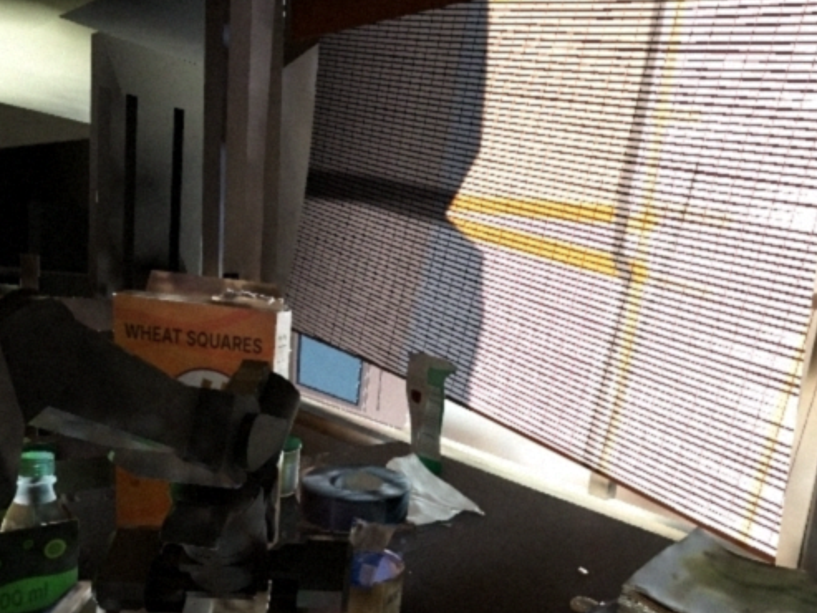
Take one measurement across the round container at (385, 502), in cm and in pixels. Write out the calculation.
Physical size ≈ 14.9 cm
Edges: (299, 497), (408, 497)
Size in the image = 408 - 299 = 109 px
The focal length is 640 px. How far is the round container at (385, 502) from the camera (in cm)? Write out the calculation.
Depth = focal length · physical size / size in the image = 640 · 14.9 / 109 = 87.5 cm
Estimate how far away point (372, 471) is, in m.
0.965
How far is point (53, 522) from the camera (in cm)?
53.6
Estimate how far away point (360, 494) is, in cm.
87.0
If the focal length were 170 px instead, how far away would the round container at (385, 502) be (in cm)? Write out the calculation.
Depth = focal length · physical size / size in the image = 170 · 14.9 / 109 = 23.2 cm
